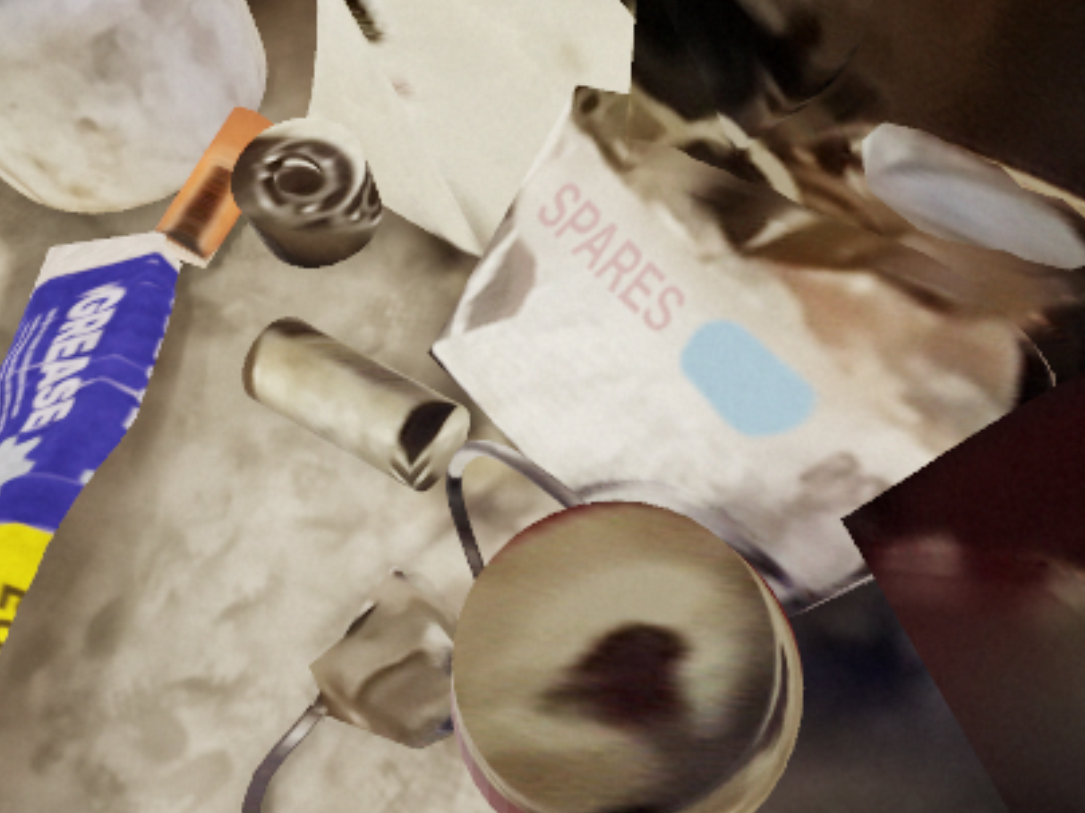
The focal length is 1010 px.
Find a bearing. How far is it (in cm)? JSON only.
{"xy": [304, 173], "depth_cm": 37.7}
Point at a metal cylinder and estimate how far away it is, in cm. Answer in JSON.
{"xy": [353, 390], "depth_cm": 32.2}
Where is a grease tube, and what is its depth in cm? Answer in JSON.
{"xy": [81, 390], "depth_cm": 33.4}
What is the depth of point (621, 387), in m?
0.295
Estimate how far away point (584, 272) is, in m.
0.301
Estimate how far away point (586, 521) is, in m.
0.190
